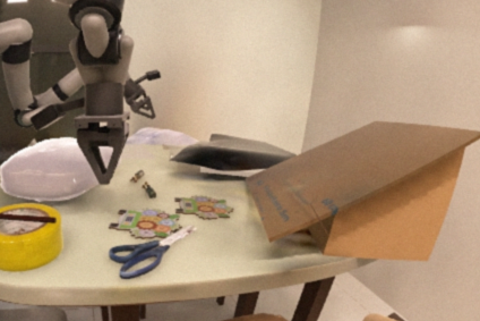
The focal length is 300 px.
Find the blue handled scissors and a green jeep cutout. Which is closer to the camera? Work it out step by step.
Blue handled scissors: pixel (133, 259), depth ≈ 36.3 cm
Green jeep cutout: pixel (207, 204), depth ≈ 58.0 cm
Compare the depths: 36.3 < 58.0
Closer to the camera: blue handled scissors
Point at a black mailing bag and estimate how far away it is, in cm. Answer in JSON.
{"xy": [239, 153], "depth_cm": 78.2}
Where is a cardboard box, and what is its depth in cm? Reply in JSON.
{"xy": [393, 213], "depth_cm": 41.0}
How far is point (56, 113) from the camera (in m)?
0.38
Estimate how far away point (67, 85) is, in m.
0.79
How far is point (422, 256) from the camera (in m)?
0.44
